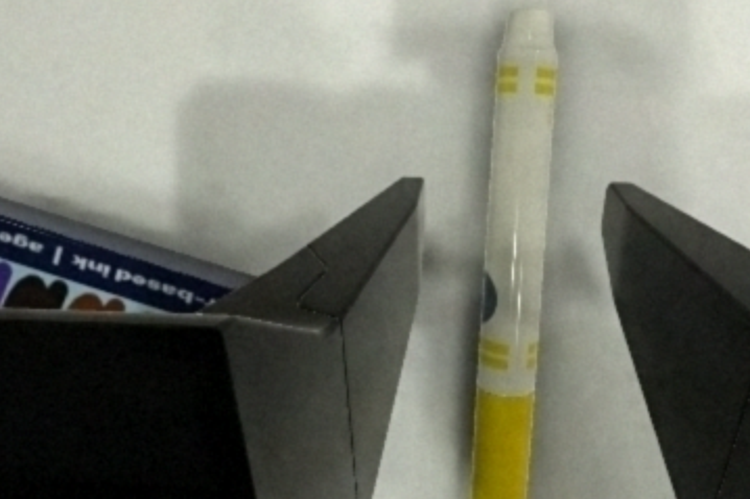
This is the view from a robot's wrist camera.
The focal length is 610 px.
Question: Figure out the length of the marker at 529,76. Give it in millimeters.
Answer: 92 mm

Question: Would a ruler show the marker at 529,76 as wider than 30 mm? Write 1 for yes and 0 for no.
Answer: 0

